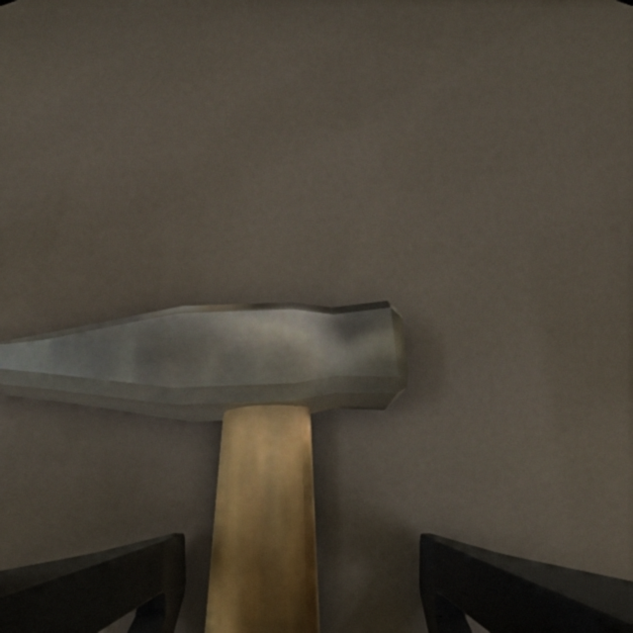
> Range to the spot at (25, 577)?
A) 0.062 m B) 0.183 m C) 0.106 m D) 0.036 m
A)
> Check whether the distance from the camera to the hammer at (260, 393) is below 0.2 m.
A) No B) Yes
B)
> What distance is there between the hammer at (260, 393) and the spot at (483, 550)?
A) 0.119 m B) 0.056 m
B)
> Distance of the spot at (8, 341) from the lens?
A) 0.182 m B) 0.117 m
B)
